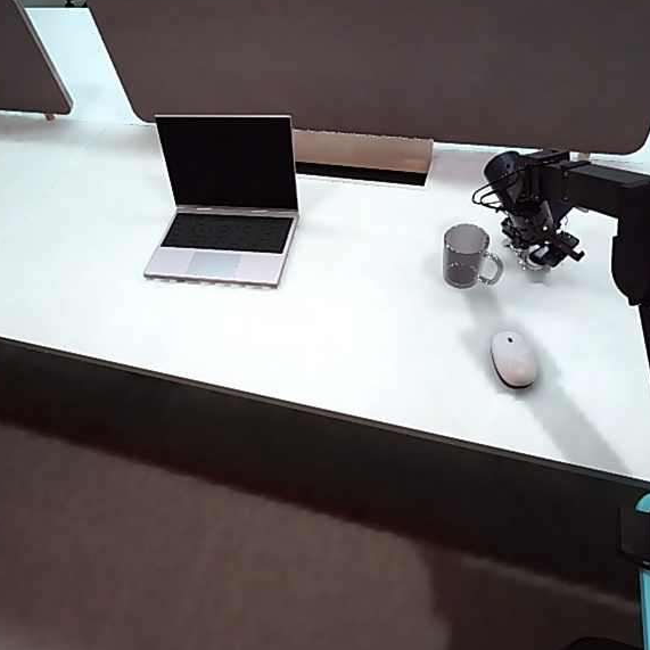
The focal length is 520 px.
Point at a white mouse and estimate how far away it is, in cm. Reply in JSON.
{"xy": [511, 350], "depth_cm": 80.9}
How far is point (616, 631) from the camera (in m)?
1.221
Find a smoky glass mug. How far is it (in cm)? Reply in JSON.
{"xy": [474, 243], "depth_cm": 92.3}
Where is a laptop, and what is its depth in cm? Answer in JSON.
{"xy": [214, 244], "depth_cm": 106.7}
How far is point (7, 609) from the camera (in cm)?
141.1
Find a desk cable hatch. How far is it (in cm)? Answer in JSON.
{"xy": [370, 155], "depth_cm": 120.8}
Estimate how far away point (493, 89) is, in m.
1.044
